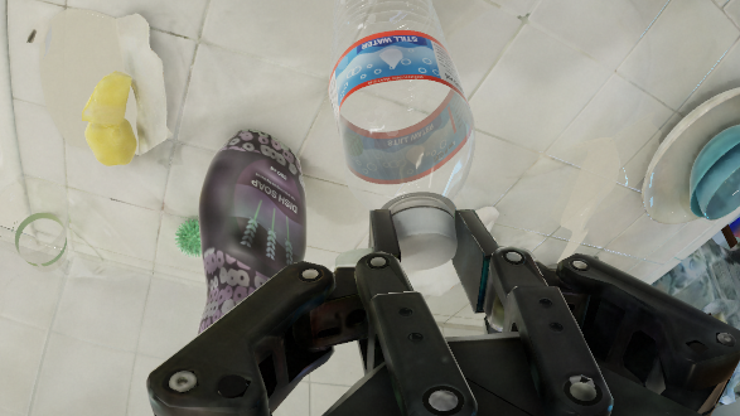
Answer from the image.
Up or down from the gripper's aim in the wrist cam: how far to the clear water bottle at (380,83)? Answer in cm. Reply in plain English.
Shift 5.1 cm up to line up.
if the hand moves 16 cm straight ahead, does it still fall short of the translucent flat scrap at (598,169)
Answer yes or no.
Yes.
Camera-to-clear water bottle at (380,83) range? Answer in cm. Reply in plain English.
The camera is 18.9 cm from the clear water bottle at (380,83).
The gripper must shift which way to line up with the translucent flat scrap at (598,169), left or right? Reply in plain English.
Should be right.
how far left or right do the fingers have to go to be in line with the clear water bottle at (380,83)
Answer in cm. Reply in plain English.
1.3 cm to the left, more or less.
